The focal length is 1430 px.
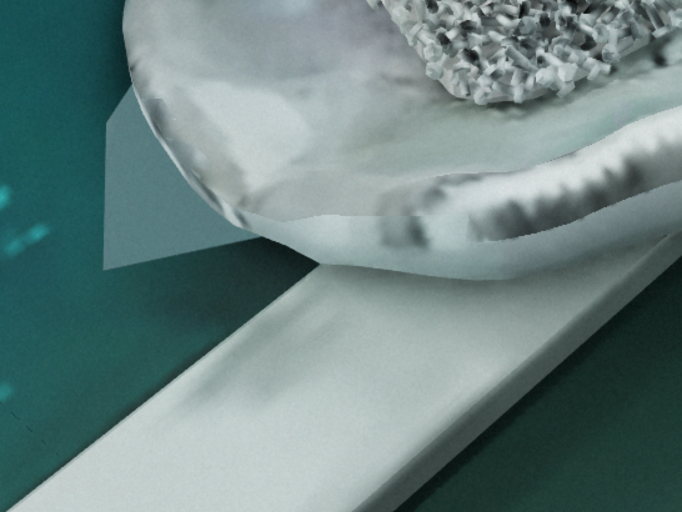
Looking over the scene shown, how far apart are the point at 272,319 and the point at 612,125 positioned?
0.058 metres

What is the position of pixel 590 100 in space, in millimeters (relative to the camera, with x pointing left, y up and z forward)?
(-39, 25, 224)

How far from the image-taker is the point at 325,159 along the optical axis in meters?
0.222

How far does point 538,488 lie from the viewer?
0.688 feet

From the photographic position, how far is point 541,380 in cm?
21.8

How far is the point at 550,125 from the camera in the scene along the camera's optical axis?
21.7cm

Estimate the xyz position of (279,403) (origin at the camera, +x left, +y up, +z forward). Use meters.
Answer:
(0.009, -0.022, 0.211)

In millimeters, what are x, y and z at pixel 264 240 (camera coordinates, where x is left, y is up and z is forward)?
(12, 2, 230)

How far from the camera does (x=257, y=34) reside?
23.9cm

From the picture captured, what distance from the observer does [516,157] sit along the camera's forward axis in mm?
211

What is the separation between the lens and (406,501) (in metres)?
0.211

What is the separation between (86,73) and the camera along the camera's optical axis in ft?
0.819

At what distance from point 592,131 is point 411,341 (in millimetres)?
41

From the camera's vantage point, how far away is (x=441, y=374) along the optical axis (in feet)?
0.691
